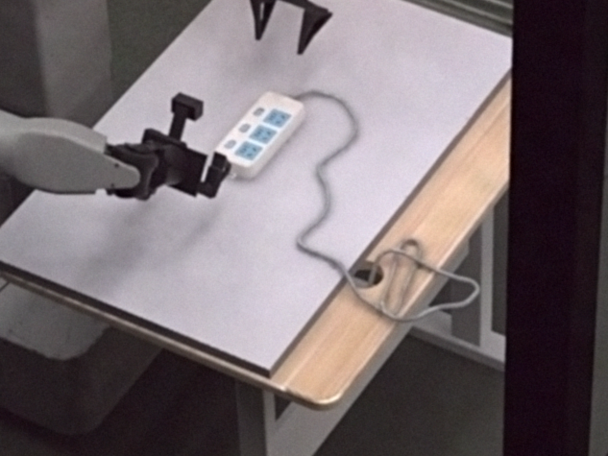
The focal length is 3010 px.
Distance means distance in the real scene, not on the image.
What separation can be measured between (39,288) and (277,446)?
1.468 ft

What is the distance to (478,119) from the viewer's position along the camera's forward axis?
4.692 metres

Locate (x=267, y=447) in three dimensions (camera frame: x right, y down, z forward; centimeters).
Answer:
(-5.5, 33.0, 450.3)

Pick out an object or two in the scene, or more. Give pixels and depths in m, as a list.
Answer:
- white power strip [255, 141]: 4.596 m

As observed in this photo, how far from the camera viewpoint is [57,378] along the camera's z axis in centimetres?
494.2

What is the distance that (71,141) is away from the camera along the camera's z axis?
4227mm

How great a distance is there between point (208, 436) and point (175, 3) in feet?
3.746

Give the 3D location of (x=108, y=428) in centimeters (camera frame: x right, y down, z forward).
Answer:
(-33.4, 34.2, 512.3)

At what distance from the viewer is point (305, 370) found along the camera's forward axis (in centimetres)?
432.4

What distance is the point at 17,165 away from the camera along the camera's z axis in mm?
4239

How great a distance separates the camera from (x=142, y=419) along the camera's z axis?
5.136 metres

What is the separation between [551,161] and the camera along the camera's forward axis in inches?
109.50

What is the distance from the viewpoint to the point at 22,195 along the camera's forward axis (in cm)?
499.5

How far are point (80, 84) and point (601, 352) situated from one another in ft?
3.469
